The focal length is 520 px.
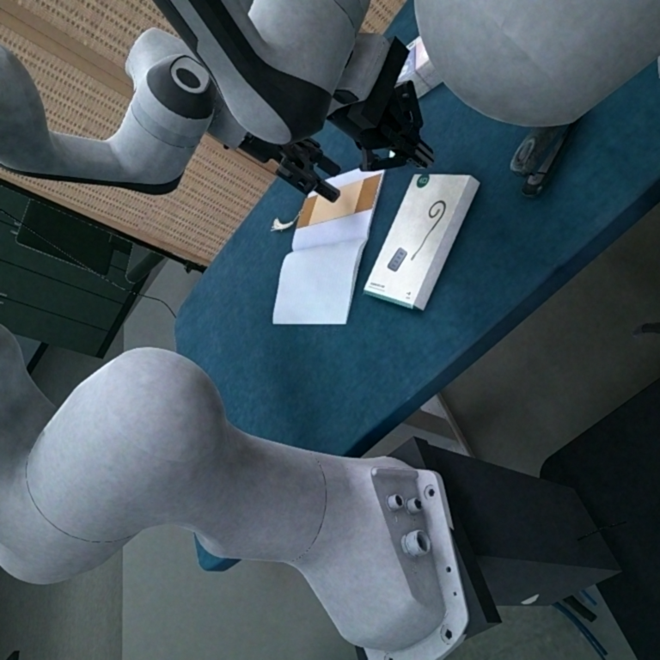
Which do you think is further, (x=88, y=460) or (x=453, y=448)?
(x=453, y=448)

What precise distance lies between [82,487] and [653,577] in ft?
3.277

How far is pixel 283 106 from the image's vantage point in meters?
0.437

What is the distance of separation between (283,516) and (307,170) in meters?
0.519

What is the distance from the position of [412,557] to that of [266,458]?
179mm

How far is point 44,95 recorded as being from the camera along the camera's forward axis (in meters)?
1.473

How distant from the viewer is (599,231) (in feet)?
1.811

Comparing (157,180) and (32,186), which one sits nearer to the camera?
(157,180)

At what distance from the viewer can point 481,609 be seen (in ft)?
1.597

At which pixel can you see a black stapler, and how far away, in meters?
(537, 159), 0.595 meters

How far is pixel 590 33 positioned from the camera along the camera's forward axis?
0.186 metres

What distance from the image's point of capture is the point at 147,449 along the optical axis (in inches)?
12.90

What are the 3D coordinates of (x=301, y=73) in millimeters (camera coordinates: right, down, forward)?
(-24, -213, 434)

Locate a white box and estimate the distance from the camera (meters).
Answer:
(406, 277), 0.713 meters

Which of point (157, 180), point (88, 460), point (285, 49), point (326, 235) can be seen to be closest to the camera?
point (88, 460)

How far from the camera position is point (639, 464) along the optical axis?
100.1 centimetres

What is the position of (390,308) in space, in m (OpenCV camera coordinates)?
(0.087, -0.032, 0.750)

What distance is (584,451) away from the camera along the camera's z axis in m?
1.083

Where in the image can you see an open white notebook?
(341, 242)

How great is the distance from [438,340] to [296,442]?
0.288 metres
